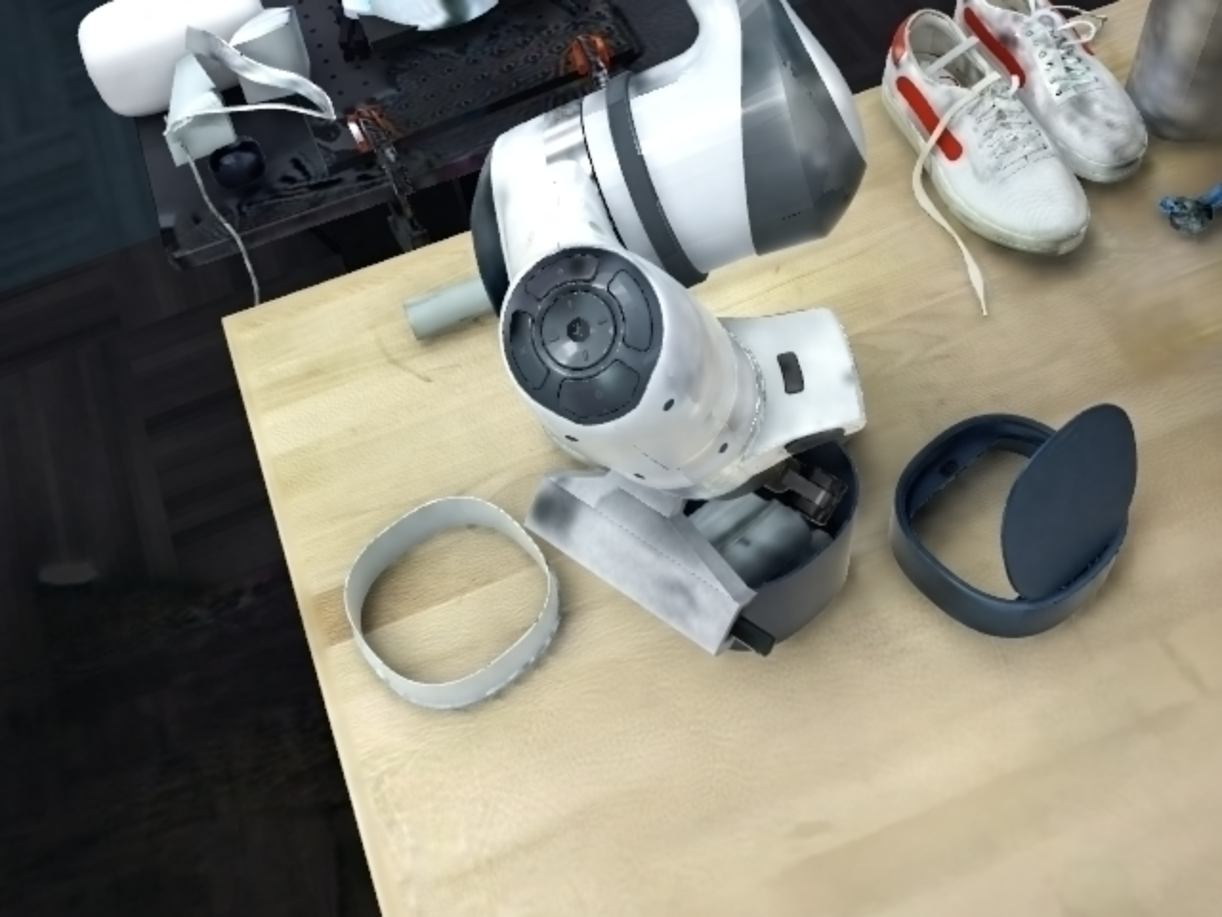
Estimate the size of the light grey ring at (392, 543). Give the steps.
Actual size ≈ 13.5 cm
Opposite edges: (370, 664), (534, 541)
Size in pixels = √((534 - 370)² + (664 - 541)²) = 205 px
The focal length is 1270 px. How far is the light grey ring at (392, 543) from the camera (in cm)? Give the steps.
Depth = focal length · actual size / size in pixels = 1270 · 13.5 / 205 = 83.6 cm
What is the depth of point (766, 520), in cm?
80.3
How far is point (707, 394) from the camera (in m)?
0.543
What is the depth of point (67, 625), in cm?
188.6
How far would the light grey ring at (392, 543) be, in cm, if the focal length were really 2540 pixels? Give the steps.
Depth = focal length · actual size / size in pixels = 2540 · 13.5 / 205 = 167.3 cm
